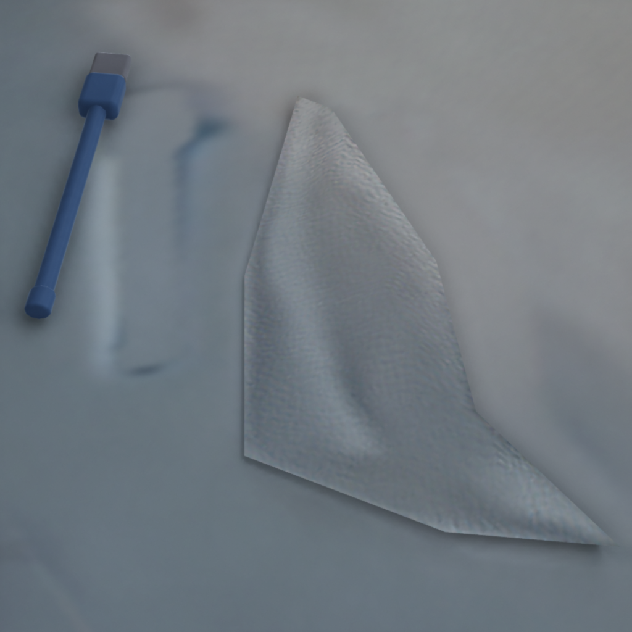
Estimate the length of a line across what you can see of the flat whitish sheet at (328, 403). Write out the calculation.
Actual size ≈ 6.6 cm
Endpoints: (247, 456), (452, 324)
Apparent size = sqrt((452 - 247)^2 + (456 - 324)^2) = 244 px
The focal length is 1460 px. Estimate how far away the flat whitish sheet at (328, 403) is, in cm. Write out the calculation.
Depth = focal length * actual size / apparent size = 1460 * 6.6 / 244 = 39.5 cm
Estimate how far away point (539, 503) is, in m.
0.363
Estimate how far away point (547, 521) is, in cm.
36.1
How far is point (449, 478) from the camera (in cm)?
36.8
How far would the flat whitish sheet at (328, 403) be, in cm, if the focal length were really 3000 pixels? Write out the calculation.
Depth = focal length * actual size / apparent size = 3000 * 6.6 / 244 = 81.1 cm
